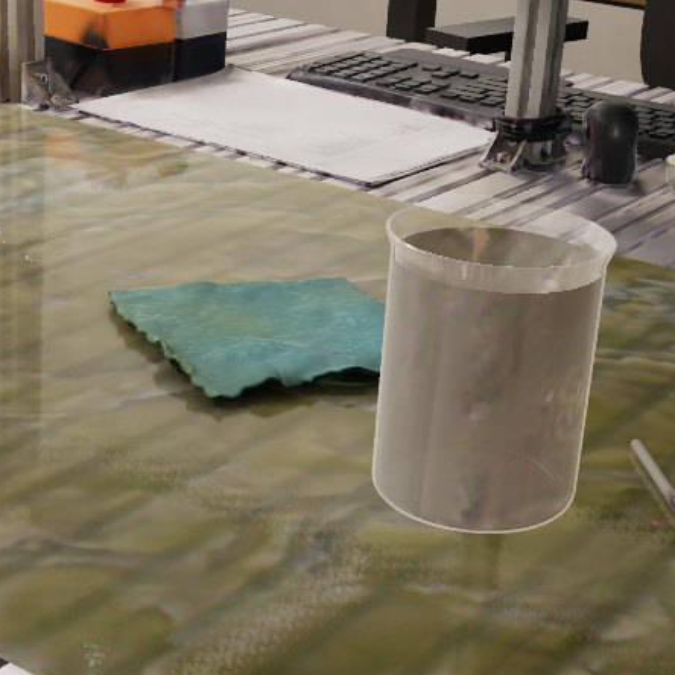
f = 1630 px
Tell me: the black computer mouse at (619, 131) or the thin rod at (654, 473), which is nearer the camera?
I'd say the thin rod.
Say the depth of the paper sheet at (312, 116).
It's roughly 135.5 centimetres from the lens.
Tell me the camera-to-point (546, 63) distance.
124.3 centimetres, roughly.
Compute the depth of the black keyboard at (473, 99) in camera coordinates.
Its depth is about 138.2 centimetres.
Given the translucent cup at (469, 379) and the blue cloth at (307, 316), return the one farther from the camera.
The farther one is the blue cloth.
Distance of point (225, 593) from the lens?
Maybe 62.3 centimetres.
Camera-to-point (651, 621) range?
62.7 centimetres.
